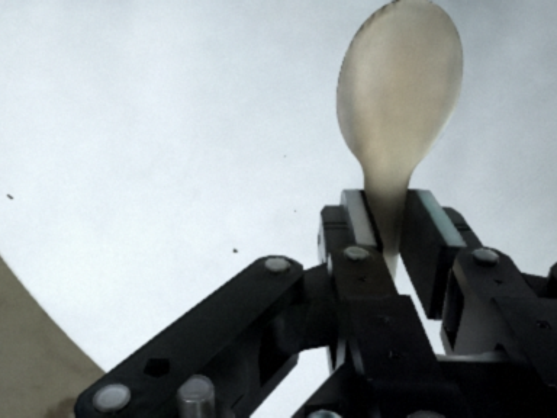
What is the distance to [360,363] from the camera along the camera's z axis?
8.9 cm

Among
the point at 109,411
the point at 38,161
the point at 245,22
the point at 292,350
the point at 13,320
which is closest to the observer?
the point at 109,411

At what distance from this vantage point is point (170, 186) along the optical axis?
0.306 meters

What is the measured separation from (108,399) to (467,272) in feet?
0.258

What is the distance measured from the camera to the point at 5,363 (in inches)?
50.14

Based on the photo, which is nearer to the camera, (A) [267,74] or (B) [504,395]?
(B) [504,395]

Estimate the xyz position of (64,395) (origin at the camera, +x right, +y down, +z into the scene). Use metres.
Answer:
(-0.516, 0.450, 1.319)

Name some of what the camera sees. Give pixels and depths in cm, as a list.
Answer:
- wooden spoon [401, 41]: 14.7 cm

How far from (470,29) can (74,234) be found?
23.8 centimetres

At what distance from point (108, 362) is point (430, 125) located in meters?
0.282

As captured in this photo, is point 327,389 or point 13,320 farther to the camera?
point 13,320

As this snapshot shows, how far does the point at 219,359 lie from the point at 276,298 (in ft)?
0.062

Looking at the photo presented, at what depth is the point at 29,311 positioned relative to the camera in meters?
1.212

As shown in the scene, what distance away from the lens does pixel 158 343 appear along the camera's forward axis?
97mm

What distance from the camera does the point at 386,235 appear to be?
0.170 m

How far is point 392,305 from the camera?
102 mm

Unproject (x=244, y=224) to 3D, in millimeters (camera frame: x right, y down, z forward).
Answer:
(-20, 9, 317)

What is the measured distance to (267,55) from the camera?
0.277 m
